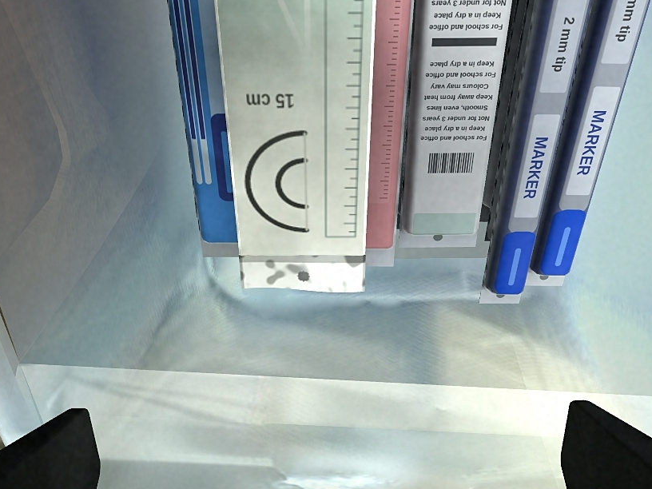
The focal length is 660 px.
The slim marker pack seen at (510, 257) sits 14.0 inches from the camera.
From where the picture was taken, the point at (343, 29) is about 10.4 inches away.
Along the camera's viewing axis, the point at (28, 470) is 3.6 inches out.
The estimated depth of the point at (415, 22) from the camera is 11.5 inches.
